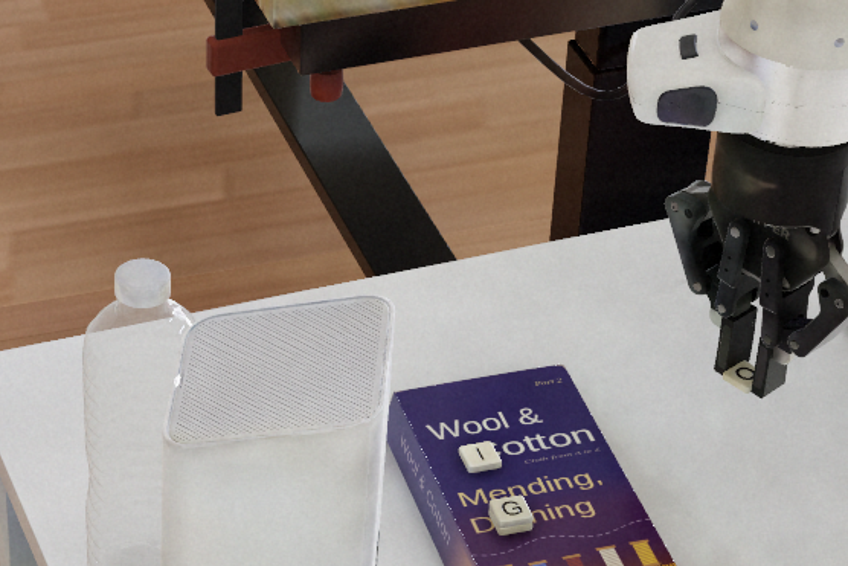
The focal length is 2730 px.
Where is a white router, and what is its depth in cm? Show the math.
Position in the image: (269, 420)
Opposite edges: (161, 450), (384, 453)
Size in the image = √((384 − 161)² + (453 − 450)²) = 223 px
Physical size ≈ 10.2 cm
Depth = focal length × physical size / size in the image = 2730 × 10.2 / 223 = 124.9 cm
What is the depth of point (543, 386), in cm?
156.2
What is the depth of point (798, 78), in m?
1.373
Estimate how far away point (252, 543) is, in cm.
128.2
